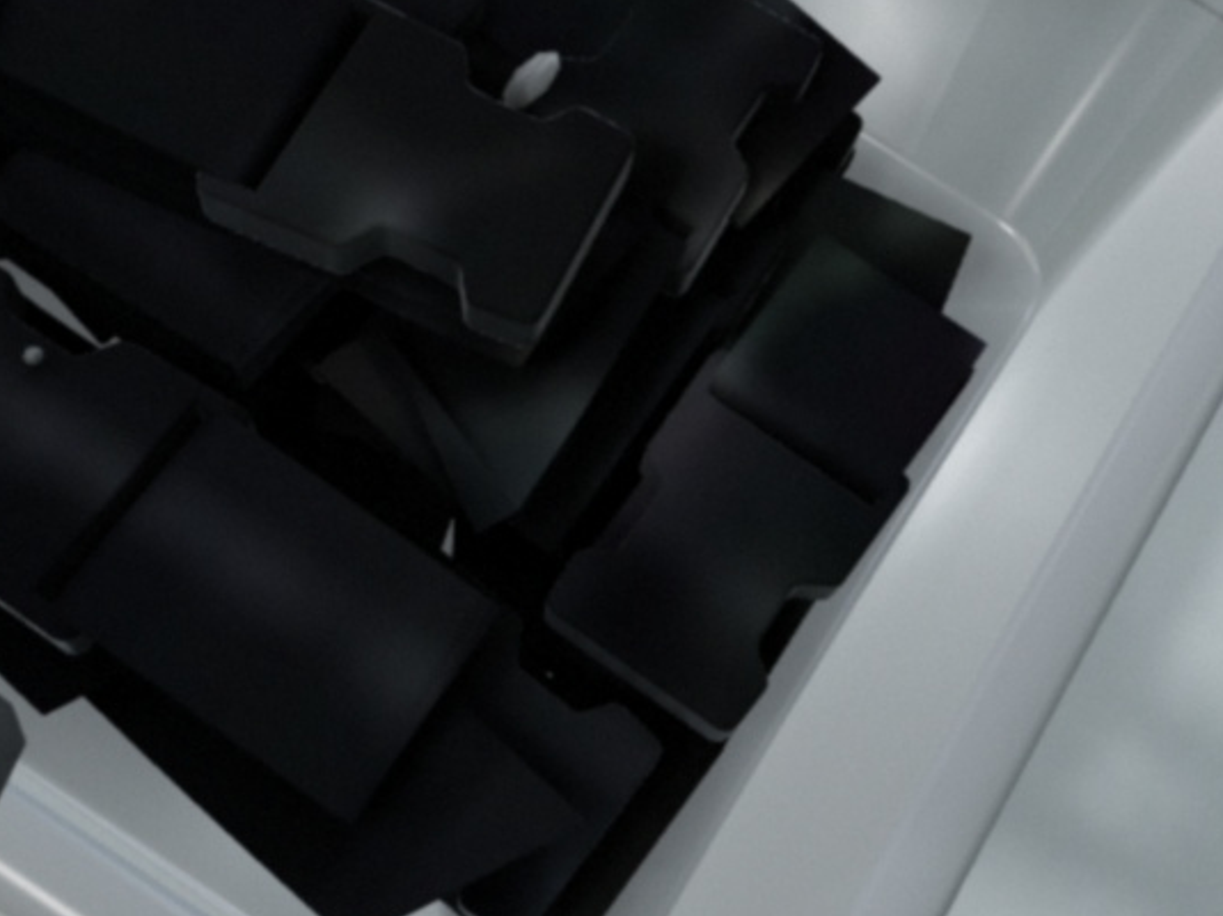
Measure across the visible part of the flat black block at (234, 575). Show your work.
Real span ~ 5.3 cm
Opposite edges: (119, 732), (311, 472)
Apparent span = sqrt((311 - 119)**2 + (732 - 472)**2) = 323 px
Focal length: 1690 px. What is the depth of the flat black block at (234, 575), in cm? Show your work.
Depth = focal length * real span / apparent span = 1690 * 5.3 / 323 = 27.7 cm
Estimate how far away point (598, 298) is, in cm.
30.1
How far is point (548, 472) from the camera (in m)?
0.31
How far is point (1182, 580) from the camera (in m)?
0.35
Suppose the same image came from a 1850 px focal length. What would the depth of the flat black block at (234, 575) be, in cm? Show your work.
Depth = focal length * real span / apparent span = 1850 * 5.3 / 323 = 30.4 cm
